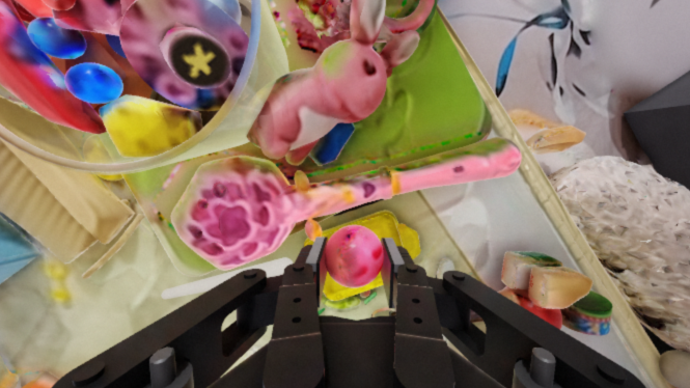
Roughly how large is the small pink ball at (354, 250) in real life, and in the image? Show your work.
Real size ≈ 3.2 cm
Opposite edges: (354, 225), (354, 288)
Size in the image = 288 − 225 = 63 px
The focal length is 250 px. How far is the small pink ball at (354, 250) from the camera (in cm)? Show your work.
Distance = focal length × real size ÷ size in the image = 250 × 3.2 ÷ 63 = 12.7 cm
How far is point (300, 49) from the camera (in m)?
0.204
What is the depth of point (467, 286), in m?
0.096
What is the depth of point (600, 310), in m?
0.223
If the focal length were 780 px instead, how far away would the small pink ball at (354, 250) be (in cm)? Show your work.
Distance = focal length × real size ÷ size in the image = 780 × 3.2 ÷ 63 = 39.6 cm
